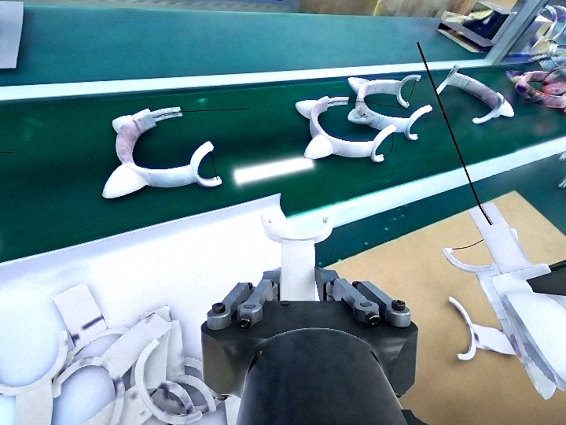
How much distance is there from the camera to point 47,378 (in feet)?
0.734

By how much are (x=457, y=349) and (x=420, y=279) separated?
0.086m

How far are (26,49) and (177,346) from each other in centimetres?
61.8

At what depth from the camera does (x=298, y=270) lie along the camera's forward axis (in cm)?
22.7

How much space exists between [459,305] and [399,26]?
3.283 feet

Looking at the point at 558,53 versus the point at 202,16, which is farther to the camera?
the point at 558,53

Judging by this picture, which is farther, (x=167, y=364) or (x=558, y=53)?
(x=558, y=53)

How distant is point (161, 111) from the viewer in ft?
1.432

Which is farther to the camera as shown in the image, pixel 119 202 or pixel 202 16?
pixel 202 16

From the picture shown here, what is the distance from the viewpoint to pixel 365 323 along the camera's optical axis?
116mm

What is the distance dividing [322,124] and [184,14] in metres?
0.500

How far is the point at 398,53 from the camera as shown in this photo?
807mm

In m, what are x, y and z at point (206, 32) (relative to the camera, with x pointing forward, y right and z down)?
(0.673, -0.186, -0.436)

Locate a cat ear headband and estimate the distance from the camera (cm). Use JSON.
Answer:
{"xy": [323, 146], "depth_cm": 46.2}

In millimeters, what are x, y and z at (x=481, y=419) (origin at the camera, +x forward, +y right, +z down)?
(266, 200, 209)

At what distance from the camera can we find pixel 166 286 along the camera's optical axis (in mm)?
292

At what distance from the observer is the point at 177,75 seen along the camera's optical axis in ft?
1.785

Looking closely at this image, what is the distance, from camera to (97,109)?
459 millimetres
